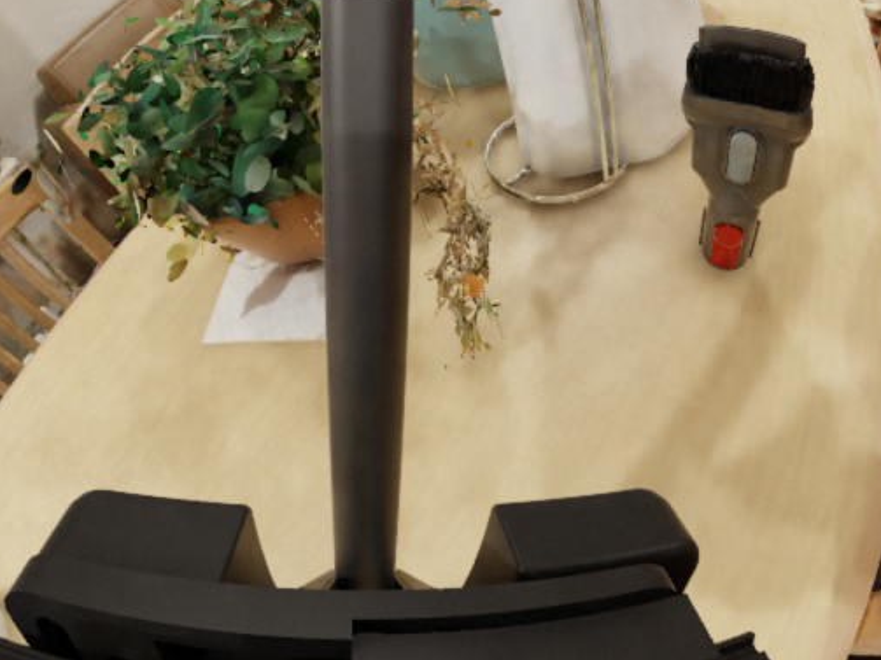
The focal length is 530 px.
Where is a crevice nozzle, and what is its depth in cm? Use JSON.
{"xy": [368, 464], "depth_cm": 10.5}
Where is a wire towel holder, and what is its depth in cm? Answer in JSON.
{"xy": [487, 163], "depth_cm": 42.7}
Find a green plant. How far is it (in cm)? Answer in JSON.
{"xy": [226, 184], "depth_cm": 31.1}
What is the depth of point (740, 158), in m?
0.22
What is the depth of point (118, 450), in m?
0.40
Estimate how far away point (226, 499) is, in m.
0.33
